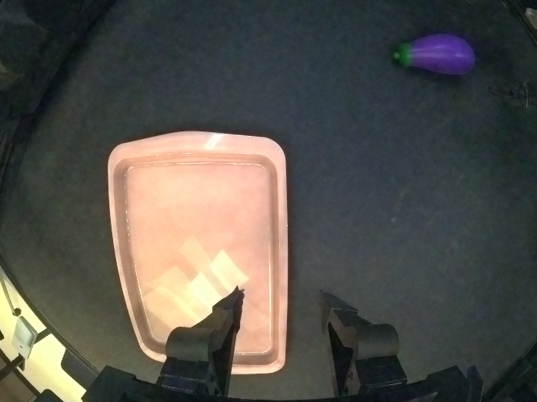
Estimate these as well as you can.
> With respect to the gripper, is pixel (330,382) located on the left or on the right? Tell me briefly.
Looks like right.
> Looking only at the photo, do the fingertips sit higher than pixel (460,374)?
Yes.
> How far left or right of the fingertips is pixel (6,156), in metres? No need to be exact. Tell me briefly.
Something like 0.34 metres to the left.
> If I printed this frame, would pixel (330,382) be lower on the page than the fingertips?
Yes.
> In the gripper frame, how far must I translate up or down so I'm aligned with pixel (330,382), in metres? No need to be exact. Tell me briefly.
Around 0.14 metres down, I think.
